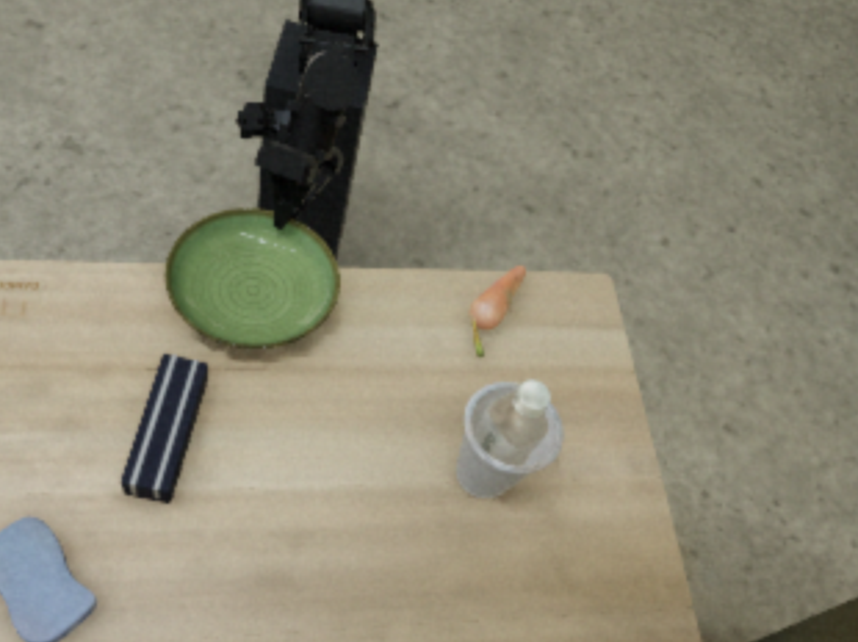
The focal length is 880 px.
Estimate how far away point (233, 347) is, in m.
1.021
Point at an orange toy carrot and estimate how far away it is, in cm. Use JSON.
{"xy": [485, 311], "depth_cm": 106.4}
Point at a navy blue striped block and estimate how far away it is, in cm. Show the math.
Location: (172, 377)
Edge pixels: (144, 497), (186, 357)
Size in the image = √((186 - 144)² + (497 - 357)²) = 146 px
Physical size ≈ 16.3 cm
Distance from the camera = focal length × physical size / size in the image = 880 × 16.3 / 146 = 98.2 cm
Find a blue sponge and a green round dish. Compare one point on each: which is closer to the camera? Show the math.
Blue sponge: at (9, 568), depth ≈ 84.3 cm
Green round dish: at (269, 275), depth ≈ 106.7 cm
Comparison: 84.3 < 106.7
Answer: blue sponge
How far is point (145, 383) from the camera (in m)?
0.979
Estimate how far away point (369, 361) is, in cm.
104.5
